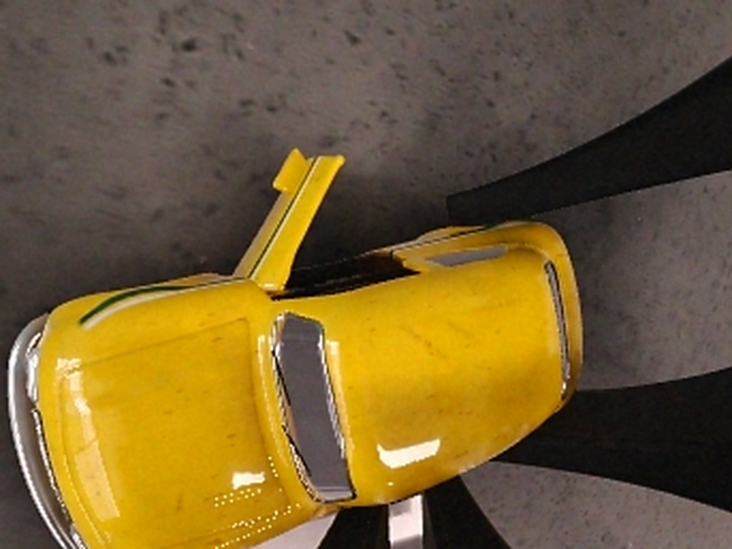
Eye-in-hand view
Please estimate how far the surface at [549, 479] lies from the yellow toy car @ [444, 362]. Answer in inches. 3.4 in
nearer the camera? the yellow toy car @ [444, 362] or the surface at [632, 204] the yellow toy car @ [444, 362]
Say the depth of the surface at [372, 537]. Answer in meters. 0.082 m
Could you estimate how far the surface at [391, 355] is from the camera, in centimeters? 7.4 cm
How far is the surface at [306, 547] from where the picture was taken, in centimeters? 11.0 cm
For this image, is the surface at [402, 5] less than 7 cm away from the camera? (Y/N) N
